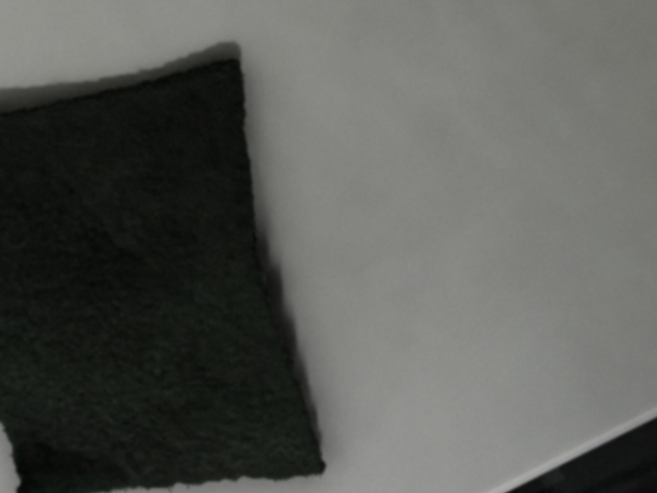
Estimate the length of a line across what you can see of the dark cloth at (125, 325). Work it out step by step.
Real size ~ 14.3 cm
Endpoints: (77, 95), (159, 487)
Apparent size = sqrt((159 - 77)**2 + (487 - 95)**2) = 400 px
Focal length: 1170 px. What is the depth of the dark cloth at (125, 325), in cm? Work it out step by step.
Depth = focal length * real size / apparent size = 1170 * 14.3 / 400 = 41.8 cm
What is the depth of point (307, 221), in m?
0.41
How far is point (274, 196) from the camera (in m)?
0.41
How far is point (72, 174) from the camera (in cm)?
41.5
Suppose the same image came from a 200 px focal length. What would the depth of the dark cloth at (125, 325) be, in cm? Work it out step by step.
Depth = focal length * real size / apparent size = 200 * 14.3 / 400 = 7.2 cm
